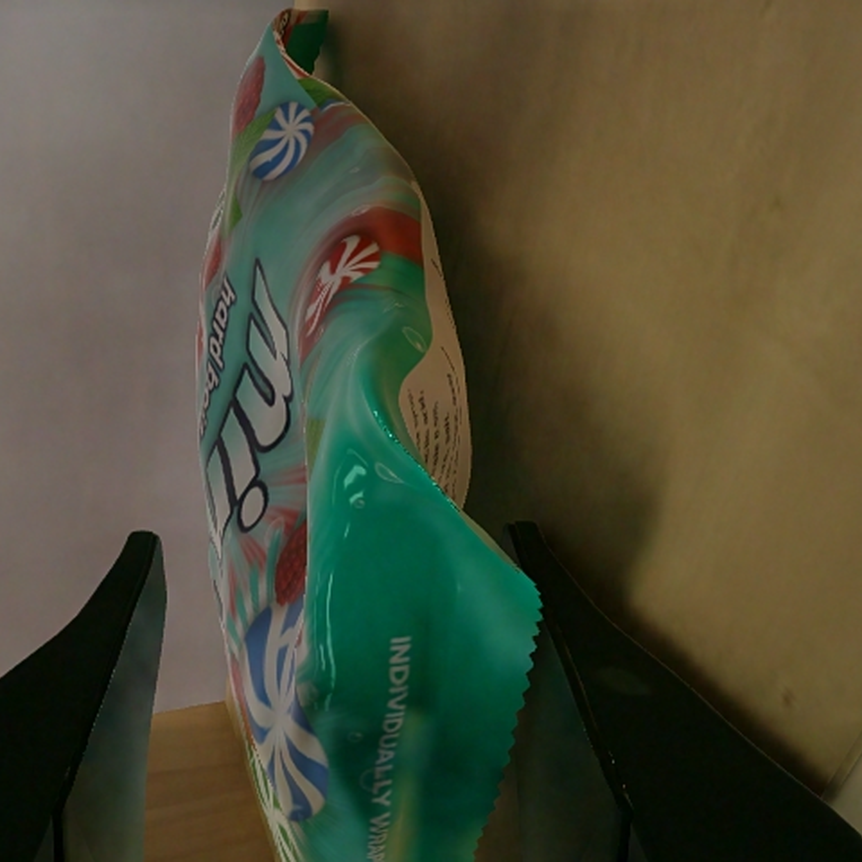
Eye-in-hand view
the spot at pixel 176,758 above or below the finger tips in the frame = below
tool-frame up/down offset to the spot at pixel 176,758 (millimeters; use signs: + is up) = -145
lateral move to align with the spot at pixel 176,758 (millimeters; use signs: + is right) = -50
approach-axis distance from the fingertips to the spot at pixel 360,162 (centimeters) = 3.5
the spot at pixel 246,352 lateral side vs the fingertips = left
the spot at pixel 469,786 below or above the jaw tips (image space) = below
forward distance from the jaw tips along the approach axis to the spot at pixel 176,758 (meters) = 0.165
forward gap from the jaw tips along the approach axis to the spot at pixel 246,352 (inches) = 1.7
